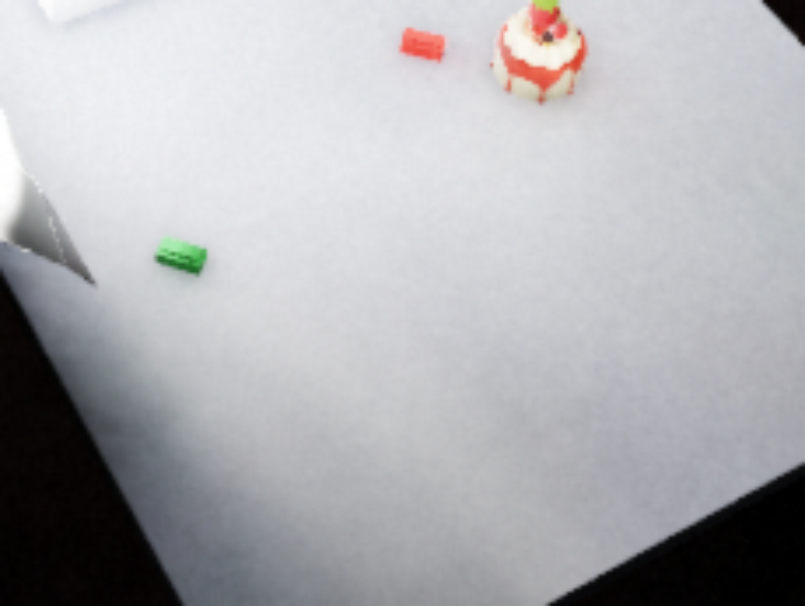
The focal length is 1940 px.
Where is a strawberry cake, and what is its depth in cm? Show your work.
Location: (530, 40)
Endpoints: (506, 90), (573, 23)
Apparent size = √((573 − 506)² + (90 − 23)²) = 95 px
Physical size ≈ 6.9 cm
Depth = focal length × physical size ÷ apparent size = 1940 × 6.9 ÷ 95 = 140.9 cm
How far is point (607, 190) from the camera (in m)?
1.361
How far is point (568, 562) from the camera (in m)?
1.180
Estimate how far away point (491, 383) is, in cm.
125.5
